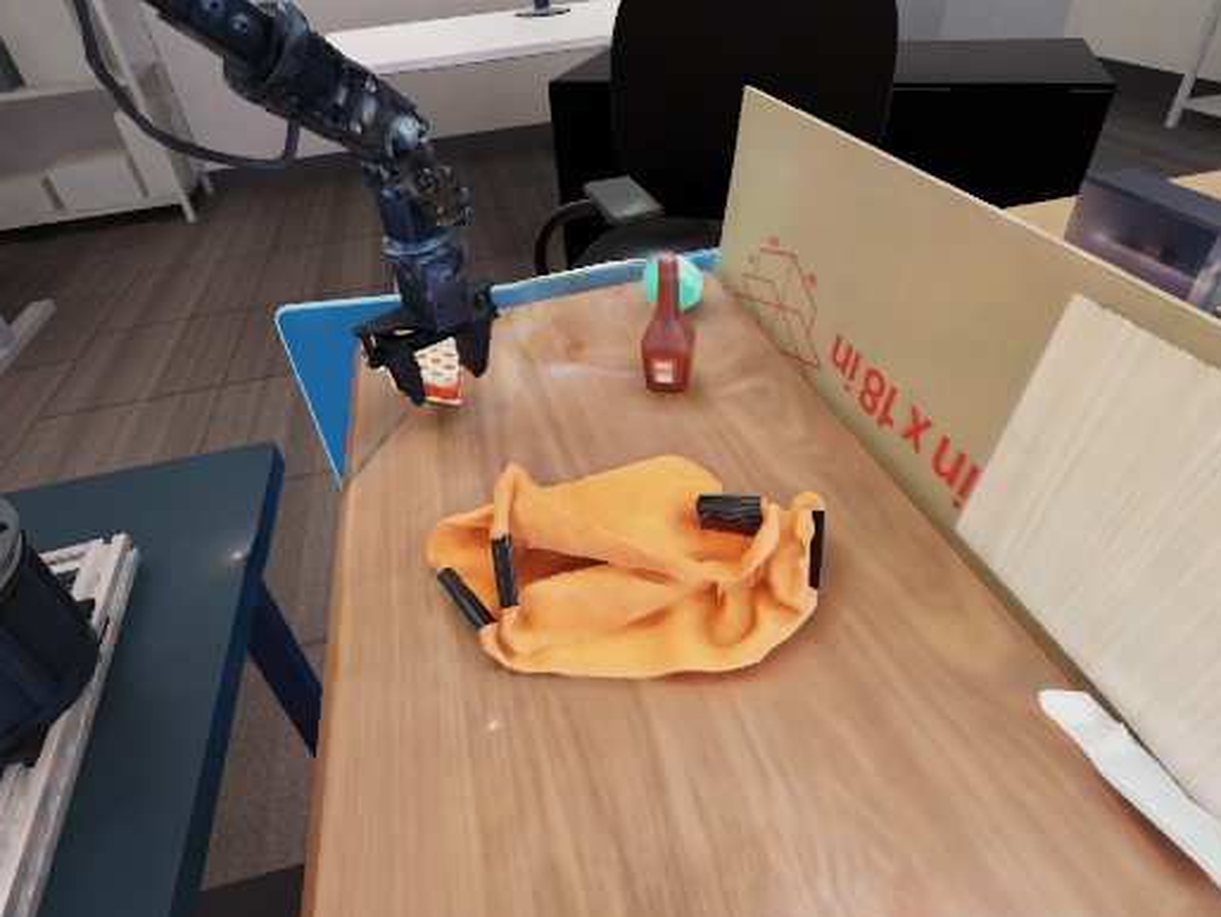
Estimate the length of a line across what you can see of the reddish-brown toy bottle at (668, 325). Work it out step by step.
Actual size ≈ 10.5 cm
Edge pixels: (668, 252), (668, 394)
Size in the image = 394 - 252 = 142 px
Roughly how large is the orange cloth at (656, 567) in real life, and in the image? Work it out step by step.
Actual size ≈ 20.4 cm
Edge pixels: (435, 567), (821, 567)
Size in the image = 821 - 435 = 386 px
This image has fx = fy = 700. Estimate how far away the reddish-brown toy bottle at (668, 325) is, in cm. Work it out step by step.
Distance = focal length * actual size / size in the image = 700 * 10.5 / 142 = 51.8 cm
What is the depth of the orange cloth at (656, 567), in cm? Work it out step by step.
Distance = focal length * actual size / size in the image = 700 * 20.4 / 386 = 37.0 cm
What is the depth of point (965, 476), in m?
0.375
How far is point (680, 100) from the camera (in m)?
1.252
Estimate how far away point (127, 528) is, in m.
0.449
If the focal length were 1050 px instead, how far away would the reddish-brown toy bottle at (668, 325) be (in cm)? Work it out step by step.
Distance = focal length * actual size / size in the image = 1050 * 10.5 / 142 = 77.6 cm
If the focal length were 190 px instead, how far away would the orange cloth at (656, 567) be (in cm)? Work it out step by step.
Distance = focal length * actual size / size in the image = 190 * 20.4 / 386 = 10.0 cm
